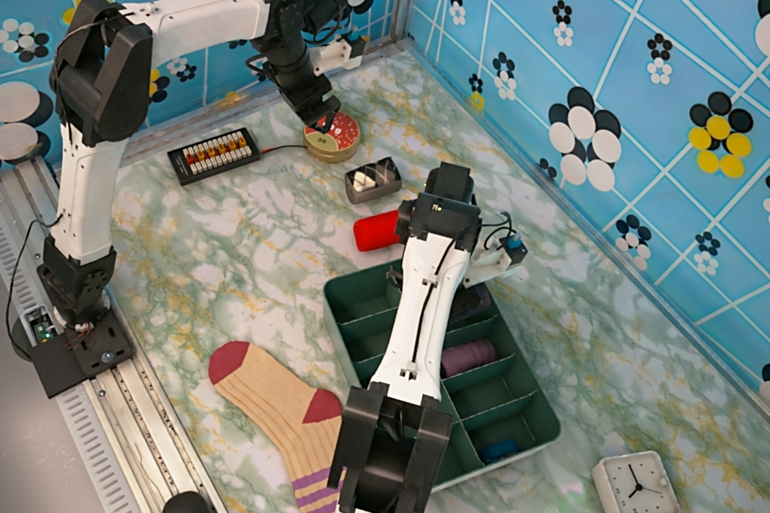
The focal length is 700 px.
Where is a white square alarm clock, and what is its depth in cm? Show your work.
Pixel: (639, 482)
Opposite edges: (601, 500), (667, 478)
Size in the image = sqrt((667 - 601)^2 + (500 - 478)^2) = 70 px
Real size: about 8.9 cm
Depth = focal length * real size / size in the image = 700 * 8.9 / 70 = 89.0 cm
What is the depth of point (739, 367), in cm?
104.8
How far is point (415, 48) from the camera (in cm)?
141.2
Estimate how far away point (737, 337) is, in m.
1.030
